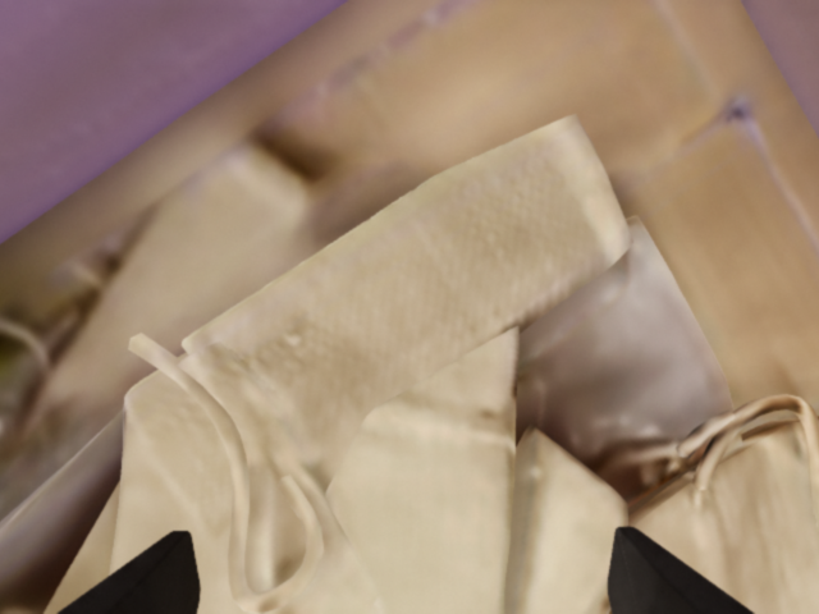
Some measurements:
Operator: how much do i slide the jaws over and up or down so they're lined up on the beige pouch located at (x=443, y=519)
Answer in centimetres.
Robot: right by 0.7, then up by 0.1
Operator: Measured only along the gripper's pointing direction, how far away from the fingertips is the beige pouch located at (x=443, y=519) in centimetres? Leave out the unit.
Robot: 0.9
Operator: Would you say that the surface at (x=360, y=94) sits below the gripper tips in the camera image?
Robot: no
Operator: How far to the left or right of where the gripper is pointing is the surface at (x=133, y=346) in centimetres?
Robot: left by 4.6
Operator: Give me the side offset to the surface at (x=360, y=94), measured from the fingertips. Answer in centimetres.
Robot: left by 0.9
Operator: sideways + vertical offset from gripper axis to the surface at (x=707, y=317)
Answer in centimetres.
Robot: right by 6.8, then up by 2.2
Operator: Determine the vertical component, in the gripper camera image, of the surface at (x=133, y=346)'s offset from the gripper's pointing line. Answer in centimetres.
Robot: up by 3.1
